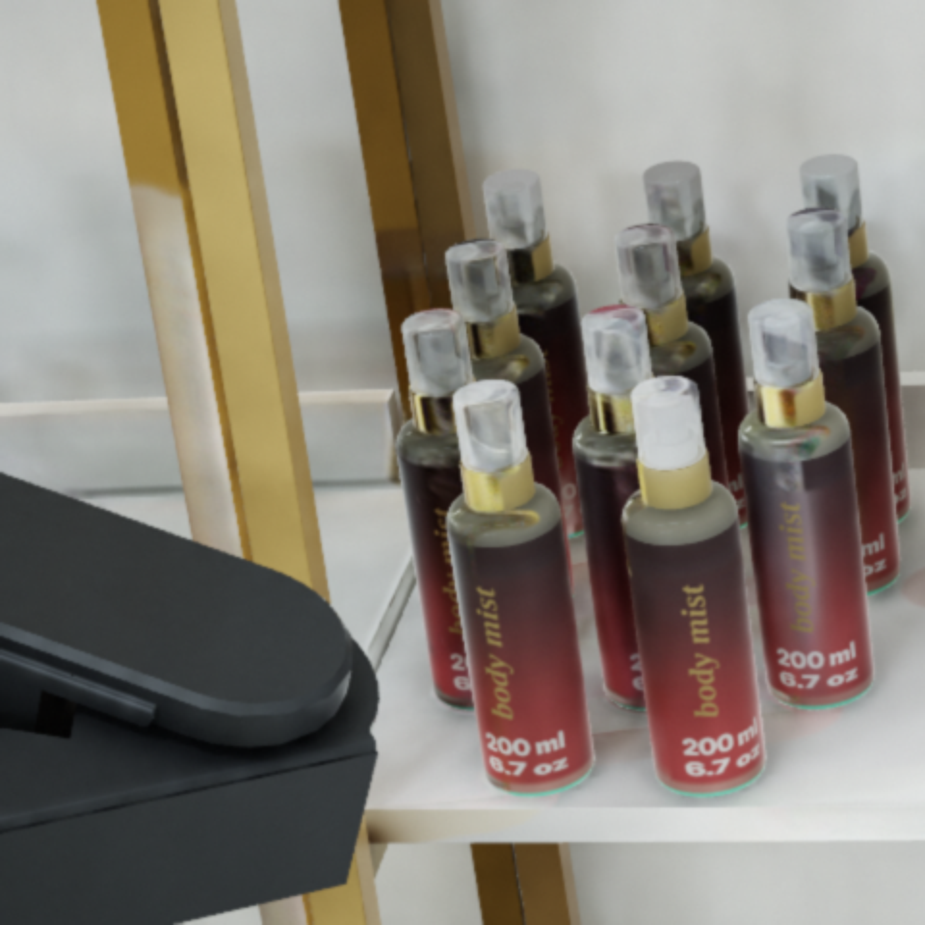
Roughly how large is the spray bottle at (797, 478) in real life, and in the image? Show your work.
True size ≈ 18.5 cm
Endpoints: (779, 299), (822, 708)
Size in the image = √((822 - 779)² + (708 - 299)²) = 411 px
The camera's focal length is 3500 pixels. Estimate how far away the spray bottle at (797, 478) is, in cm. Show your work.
Distance from the camera = focal length × true size / size in the image = 3500 × 18.5 / 411 = 157.5 cm
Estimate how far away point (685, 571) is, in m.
1.422
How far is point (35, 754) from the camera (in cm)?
112.7
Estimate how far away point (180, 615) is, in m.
1.167
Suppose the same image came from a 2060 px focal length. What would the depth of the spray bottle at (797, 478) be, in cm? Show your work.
Distance from the camera = focal length × true size / size in the image = 2060 × 18.5 / 411 = 92.7 cm
